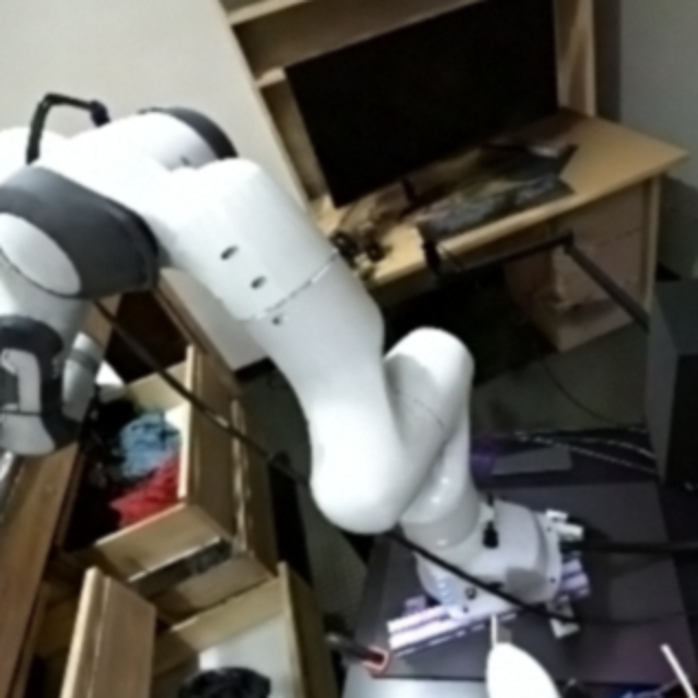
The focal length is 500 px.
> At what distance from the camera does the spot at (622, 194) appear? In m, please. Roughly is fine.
1.7
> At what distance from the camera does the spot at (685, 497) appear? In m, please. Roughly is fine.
0.7
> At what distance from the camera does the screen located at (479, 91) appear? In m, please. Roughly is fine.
1.7
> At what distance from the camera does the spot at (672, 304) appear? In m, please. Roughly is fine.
0.6
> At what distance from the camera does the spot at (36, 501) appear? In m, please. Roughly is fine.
1.1
